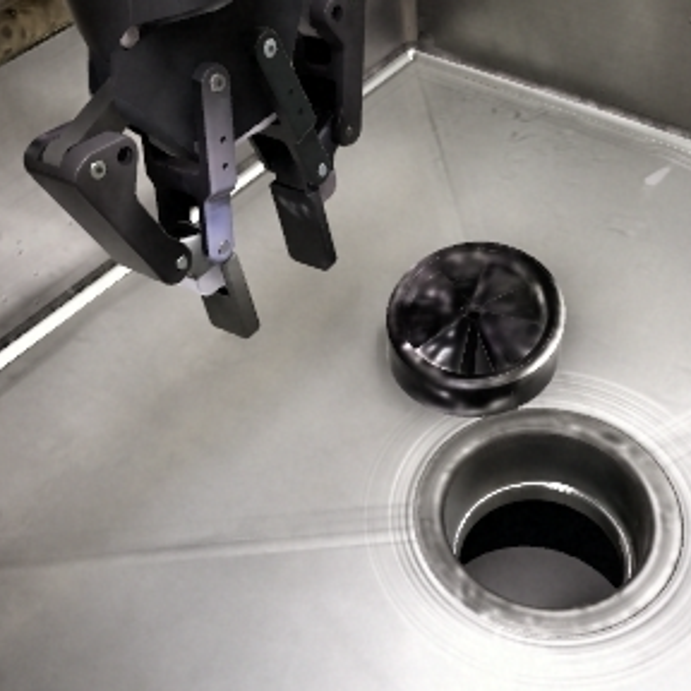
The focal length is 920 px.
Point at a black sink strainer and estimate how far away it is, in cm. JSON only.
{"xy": [497, 353], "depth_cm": 43.6}
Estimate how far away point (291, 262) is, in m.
0.514
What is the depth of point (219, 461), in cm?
42.9
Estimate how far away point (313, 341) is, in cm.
47.4
